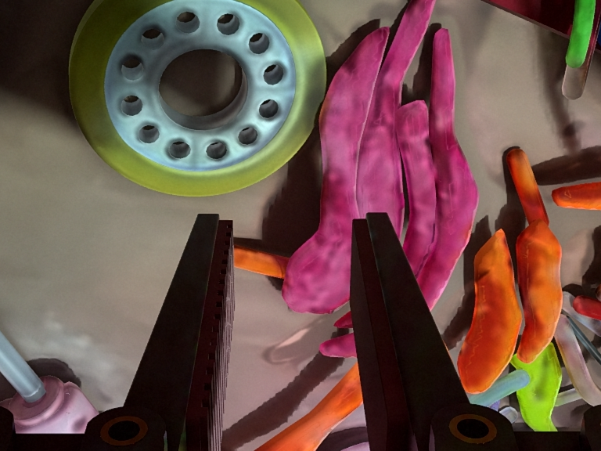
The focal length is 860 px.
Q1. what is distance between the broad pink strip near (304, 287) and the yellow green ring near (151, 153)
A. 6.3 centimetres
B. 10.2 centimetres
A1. A

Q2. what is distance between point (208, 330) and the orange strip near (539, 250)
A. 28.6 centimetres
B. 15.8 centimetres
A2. B

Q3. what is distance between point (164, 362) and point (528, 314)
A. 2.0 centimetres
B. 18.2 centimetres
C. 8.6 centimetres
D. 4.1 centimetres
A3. B

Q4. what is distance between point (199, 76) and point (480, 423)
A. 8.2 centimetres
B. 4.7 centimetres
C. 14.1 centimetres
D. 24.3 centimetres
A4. C

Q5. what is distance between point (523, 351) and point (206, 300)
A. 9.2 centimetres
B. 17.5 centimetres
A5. B

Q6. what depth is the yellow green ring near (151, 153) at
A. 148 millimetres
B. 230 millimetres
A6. B

